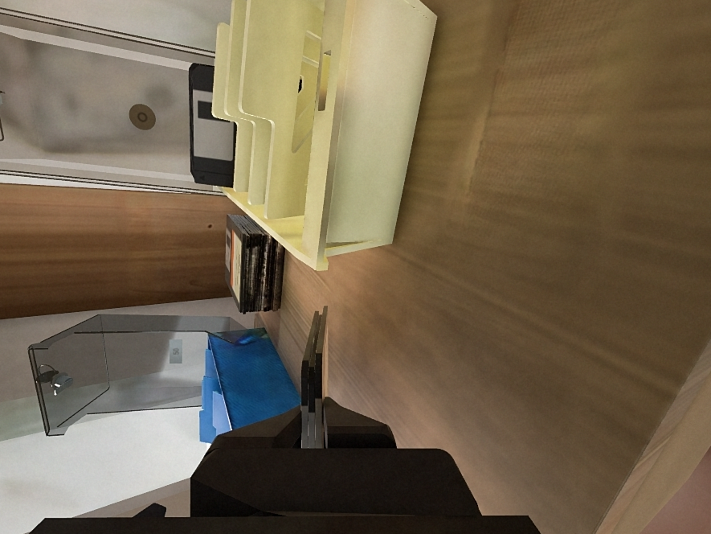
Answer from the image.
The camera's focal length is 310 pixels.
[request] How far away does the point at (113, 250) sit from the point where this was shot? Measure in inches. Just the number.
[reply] 24.1
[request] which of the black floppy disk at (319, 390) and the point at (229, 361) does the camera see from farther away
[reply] point at (229, 361)
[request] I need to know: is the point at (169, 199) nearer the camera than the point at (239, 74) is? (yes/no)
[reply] No.
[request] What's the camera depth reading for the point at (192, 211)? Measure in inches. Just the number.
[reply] 27.0
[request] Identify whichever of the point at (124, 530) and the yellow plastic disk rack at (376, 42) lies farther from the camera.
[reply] yellow plastic disk rack at (376, 42)
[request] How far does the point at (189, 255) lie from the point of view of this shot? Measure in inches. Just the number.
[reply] 27.1
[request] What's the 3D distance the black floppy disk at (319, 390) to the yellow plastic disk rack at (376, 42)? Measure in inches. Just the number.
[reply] 5.8
